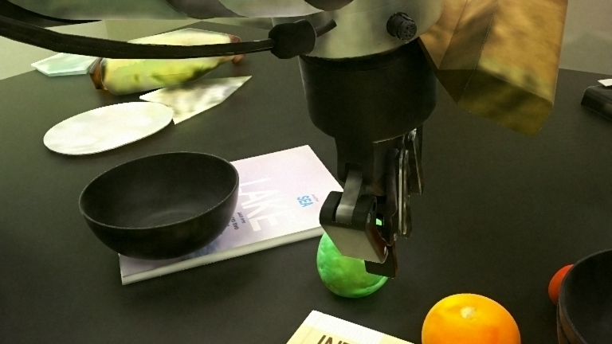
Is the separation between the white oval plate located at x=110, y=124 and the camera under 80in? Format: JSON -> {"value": true}
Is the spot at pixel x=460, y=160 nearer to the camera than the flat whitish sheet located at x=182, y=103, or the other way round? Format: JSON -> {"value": "spot at pixel x=460, y=160"}
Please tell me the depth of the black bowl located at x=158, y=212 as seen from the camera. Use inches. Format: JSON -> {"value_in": 27.3}
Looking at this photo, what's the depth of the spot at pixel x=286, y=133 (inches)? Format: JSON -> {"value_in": 36.6}
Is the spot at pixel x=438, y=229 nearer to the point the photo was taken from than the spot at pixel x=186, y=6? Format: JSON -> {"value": false}
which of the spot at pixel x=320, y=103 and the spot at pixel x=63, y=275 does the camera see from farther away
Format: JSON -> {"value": "spot at pixel x=63, y=275"}
